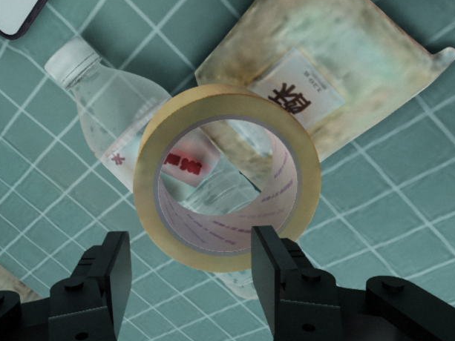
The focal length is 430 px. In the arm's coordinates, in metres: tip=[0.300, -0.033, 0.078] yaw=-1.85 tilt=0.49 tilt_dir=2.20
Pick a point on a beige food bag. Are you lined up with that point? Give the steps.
Beige food bag: pixel (333, 77)
Spot straight below the gripper: (246, 115)
Error right in the image: about 0.044 m
Error up in the image: about 0.017 m
Image right, in the arm's axes = (cos(yaw), sin(yaw)) = (cos(-1.85), sin(-1.85)) = (-0.276, -0.961)
Image up, in the arm's axes = (-sin(yaw), cos(yaw)) = (0.961, -0.276)
Move = error right * image right + error up * image up = 0.044 * (-0.276, -0.961) + 0.017 * (0.961, -0.276) = (0.004, -0.047) m
New position = tip + move = (0.300, -0.033) + (0.004, -0.047) = (0.304, -0.080) m
Length of the move = sqrt(0.004^2 + (-0.047)^2) = 0.047 m
Lined up (within 0.02 m)? 0.047 >= 0.02, so no
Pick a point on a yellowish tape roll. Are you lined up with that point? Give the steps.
Yellowish tape roll: pixel (214, 253)
Spot straight below the gripper: (246, 115)
Error right in the image: about -0.005 m
Error up in the image: about -0.055 m
Image right, in the arm's axes = (cos(yaw), sin(yaw)) = (cos(-1.85), sin(-1.85)) = (-0.276, -0.961)
Image up, in the arm's axes = (-sin(yaw), cos(yaw)) = (0.961, -0.276)
Move = error right * image right + error up * image up = -0.005 * (-0.276, -0.961) + (-0.055) * (0.961, -0.276) = (-0.051, 0.020) m
New position = tip + move = (0.300, -0.033) + (-0.051, 0.020) = (0.249, -0.013) m
Length of the move = sqrt((-0.051)^2 + 0.020^2) = 0.055 m
Lined up (within 0.02 m)? 0.055 >= 0.02, so no
